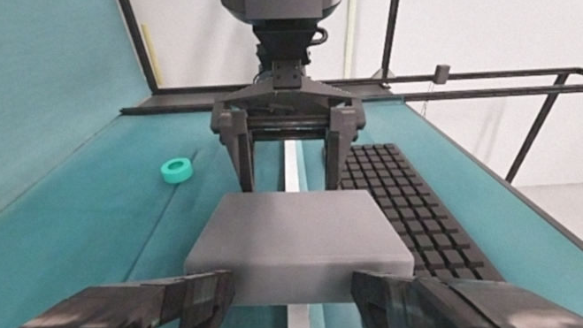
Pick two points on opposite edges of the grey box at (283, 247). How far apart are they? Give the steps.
Physical size ≈ 12.6 cm
Edges: (191, 250), (405, 245)
Size in the image = √((405 − 191)² + (250 − 245)²) = 214 px
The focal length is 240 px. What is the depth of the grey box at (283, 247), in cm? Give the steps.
Distance = focal length × physical size ÷ size in the image = 240 × 12.6 ÷ 214 = 14.1 cm
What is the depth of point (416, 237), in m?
0.250
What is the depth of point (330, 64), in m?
0.985
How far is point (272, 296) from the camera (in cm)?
13.6
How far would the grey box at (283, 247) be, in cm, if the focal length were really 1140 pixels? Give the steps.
Distance = focal length × physical size ÷ size in the image = 1140 × 12.6 ÷ 214 = 67.1 cm
